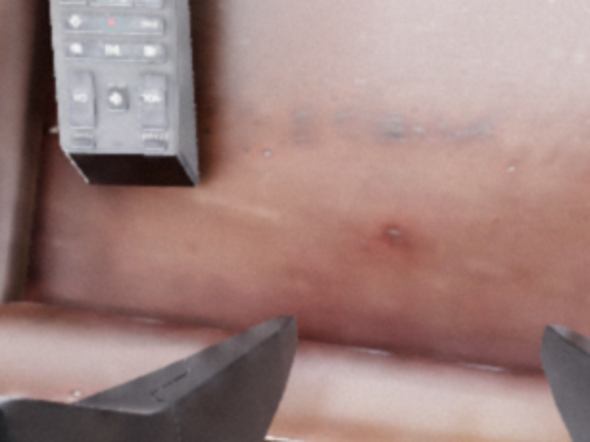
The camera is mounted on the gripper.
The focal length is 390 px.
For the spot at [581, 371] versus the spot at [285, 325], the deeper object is the spot at [285, 325].
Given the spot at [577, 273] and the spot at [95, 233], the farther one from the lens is the spot at [95, 233].
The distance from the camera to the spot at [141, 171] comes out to 17.5 cm.
